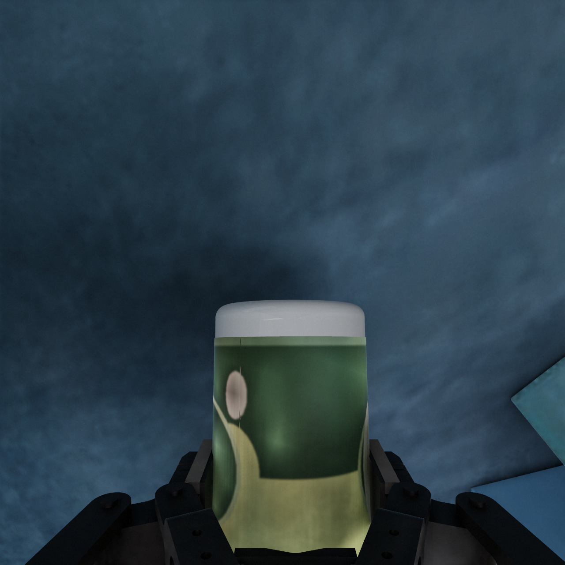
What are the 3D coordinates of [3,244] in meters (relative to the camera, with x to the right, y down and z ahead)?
(-0.135, -0.018, 0.210)

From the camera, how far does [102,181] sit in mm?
201

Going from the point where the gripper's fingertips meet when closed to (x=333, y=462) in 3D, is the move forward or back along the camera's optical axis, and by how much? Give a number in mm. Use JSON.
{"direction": "back", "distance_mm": 34}

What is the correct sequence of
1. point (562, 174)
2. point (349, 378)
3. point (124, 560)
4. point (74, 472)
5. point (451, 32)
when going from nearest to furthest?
1. point (124, 560)
2. point (349, 378)
3. point (451, 32)
4. point (562, 174)
5. point (74, 472)

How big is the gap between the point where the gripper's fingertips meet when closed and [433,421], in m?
0.12

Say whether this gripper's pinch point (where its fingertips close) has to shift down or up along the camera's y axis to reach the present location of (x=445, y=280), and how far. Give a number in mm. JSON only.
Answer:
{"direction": "up", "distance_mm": 75}

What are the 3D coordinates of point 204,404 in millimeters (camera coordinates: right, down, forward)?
(-45, 71, 252)

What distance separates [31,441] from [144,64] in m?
0.22

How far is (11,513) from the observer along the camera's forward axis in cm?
27.7

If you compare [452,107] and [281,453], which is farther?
[452,107]

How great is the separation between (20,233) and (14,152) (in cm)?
3.8

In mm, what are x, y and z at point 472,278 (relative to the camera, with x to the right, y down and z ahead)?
(100, -2, 229)

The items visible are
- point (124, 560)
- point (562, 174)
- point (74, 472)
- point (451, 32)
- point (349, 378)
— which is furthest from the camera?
point (74, 472)

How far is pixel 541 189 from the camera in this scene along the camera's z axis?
212mm

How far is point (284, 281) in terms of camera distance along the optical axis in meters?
0.22

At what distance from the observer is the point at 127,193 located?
20.3 centimetres

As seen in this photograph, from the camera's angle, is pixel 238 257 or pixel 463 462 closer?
pixel 238 257

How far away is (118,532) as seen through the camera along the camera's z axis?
0.400 ft

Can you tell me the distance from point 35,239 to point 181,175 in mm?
78

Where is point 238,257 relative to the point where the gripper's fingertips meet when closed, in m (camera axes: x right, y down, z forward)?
(-0.026, -0.087, 0.041)

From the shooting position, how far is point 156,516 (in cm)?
13.1

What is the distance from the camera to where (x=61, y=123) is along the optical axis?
0.19 metres

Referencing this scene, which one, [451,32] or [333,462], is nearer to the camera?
[333,462]

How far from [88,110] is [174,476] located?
0.15 metres

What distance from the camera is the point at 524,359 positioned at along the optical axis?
0.822 feet

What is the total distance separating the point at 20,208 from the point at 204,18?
0.12m

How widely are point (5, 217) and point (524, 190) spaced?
250 millimetres
